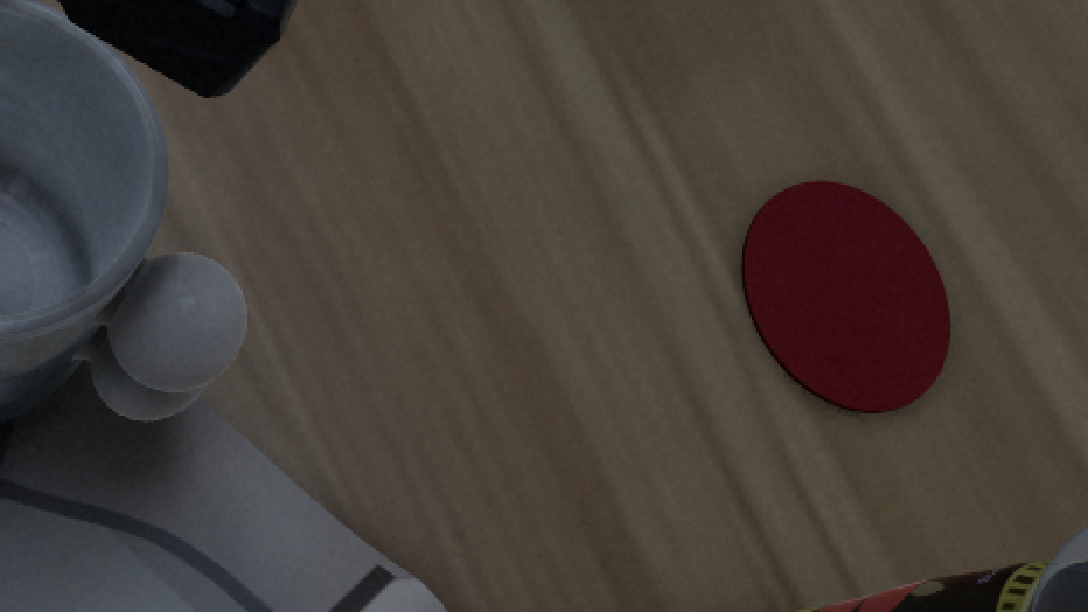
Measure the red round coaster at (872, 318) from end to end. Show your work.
Physical size ≈ 9.1 cm
Endpoints: (758, 210), (931, 382)
Size in pixels = √((931 - 758)² + (382 - 210)²) = 244 px
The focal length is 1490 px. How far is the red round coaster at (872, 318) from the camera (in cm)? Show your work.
Distance from the camera = focal length × physical size / size in pixels = 1490 × 9.1 / 244 = 55.6 cm
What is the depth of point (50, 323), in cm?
33.9
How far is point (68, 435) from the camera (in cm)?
42.4
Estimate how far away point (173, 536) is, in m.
0.423
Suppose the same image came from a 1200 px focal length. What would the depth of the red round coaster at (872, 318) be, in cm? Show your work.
Distance from the camera = focal length × physical size / size in pixels = 1200 × 9.1 / 244 = 44.8 cm
